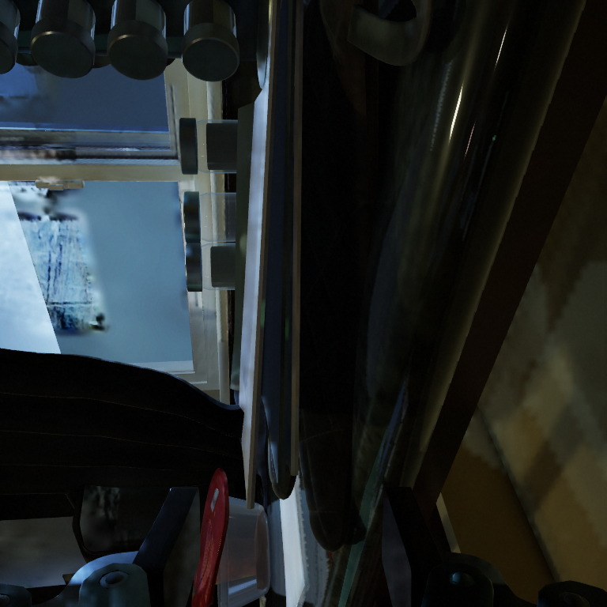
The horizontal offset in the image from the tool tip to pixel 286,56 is 0.3 centimetres to the left.
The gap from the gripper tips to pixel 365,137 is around 12.5 centimetres.
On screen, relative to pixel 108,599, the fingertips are higher.
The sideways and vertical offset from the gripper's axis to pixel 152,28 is 11.4 centimetres to the left and 23.3 centimetres up.
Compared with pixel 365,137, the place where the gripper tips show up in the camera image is lower.
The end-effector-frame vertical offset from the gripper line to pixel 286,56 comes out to 13.6 centimetres up.
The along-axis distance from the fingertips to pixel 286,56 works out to 5.6 centimetres.
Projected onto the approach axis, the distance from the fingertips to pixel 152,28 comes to 31.2 centimetres.
